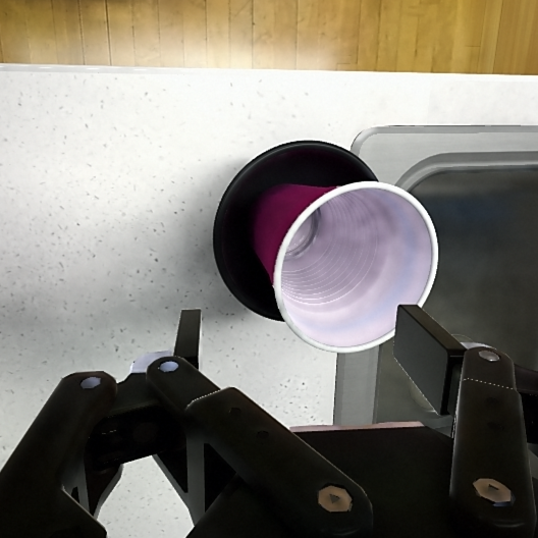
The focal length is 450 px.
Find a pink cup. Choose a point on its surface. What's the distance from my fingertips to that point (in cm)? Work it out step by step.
Where the fingertips would meet: pixel (295, 321), depth ≈ 17.1 cm
Pink cup: pixel (354, 261), depth ≈ 29.8 cm
Forward = object depth − fingertip depth = 29.8 − 17.1 = 12.7 cm
Right of the fingertips ≈ 5.3 cm
Down from the fingertips ≈ -2.0 cm
Straight-line distance = √(forward² + right² + down²) = √(12.7² + 5.3² + (-2.0)²) = 13.9 cm
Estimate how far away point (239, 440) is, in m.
0.081
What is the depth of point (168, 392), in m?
0.103
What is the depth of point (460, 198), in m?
0.535
